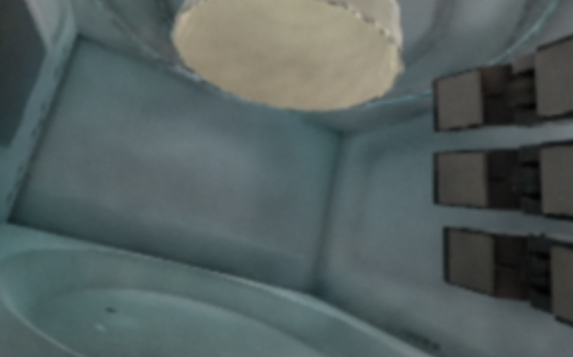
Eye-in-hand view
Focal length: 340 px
Is the cream white bowl at [257, 41] nearer to the point the photo was taken from than the spot at [549, 88]? Answer yes or no.
no
Is distance camera to the spot at [383, 234] smaller than 70 cm? Answer yes or no.
yes
What's the camera depth reading for the spot at [174, 178]? (Unit: centimetres)
30.1 cm from the camera.
What is the true 3D distance from the spot at [268, 248] to the cream white bowl at [257, 41]? (Unit: centimetres)
Just about 20.4 cm.
For this image, determine the depth of the spot at [268, 248]. (Unit: centimetres)
Estimated at 33.7 cm.
What margin of depth does the spot at [108, 236] have over the spot at [565, 200]? (Unit: centimetres)
The spot at [108, 236] sits 10.1 cm further back.
Depth to the spot at [144, 156], please. (Unit: centimetres)
Its depth is about 28.8 cm.
how far between the spot at [383, 234] and the spot at [565, 200]
(Unit: centimetres)
It's about 16.4 cm.
